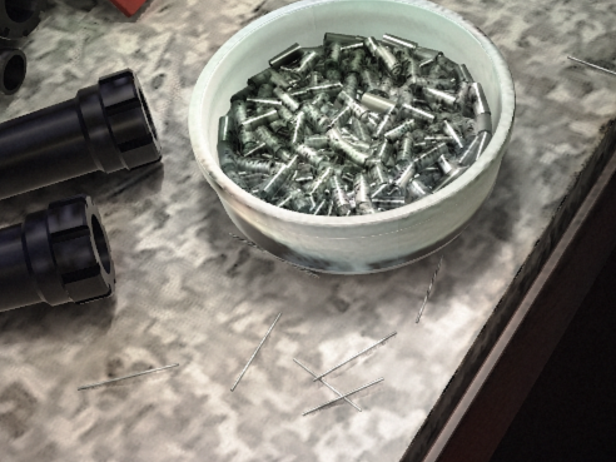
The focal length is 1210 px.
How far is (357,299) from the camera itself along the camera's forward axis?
0.904 ft

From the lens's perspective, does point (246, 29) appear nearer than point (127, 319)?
No

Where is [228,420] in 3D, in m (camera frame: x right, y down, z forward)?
(-0.017, 0.040, 0.260)

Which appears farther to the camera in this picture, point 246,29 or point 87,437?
point 246,29

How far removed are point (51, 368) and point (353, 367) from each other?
0.07m

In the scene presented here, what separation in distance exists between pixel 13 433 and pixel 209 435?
4.3 centimetres

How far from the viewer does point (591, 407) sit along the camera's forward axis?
0.74 m

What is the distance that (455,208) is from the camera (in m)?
0.27

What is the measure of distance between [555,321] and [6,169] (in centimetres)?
13.9

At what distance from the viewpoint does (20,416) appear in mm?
266

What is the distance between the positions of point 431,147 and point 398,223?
28 millimetres

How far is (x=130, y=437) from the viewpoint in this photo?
259 millimetres

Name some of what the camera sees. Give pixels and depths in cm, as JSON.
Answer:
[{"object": "black hollow cylinder", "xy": [5, 63], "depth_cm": 32.1}, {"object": "small silver cylinder", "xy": [382, 53], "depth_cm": 29.9}]

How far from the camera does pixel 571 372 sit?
2.504 ft

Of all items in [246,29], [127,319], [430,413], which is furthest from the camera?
[246,29]

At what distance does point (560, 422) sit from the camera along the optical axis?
2.412 ft

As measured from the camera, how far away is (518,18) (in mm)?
328

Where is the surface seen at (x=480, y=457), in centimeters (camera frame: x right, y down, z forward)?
(4.0, 5.3, 28.4)
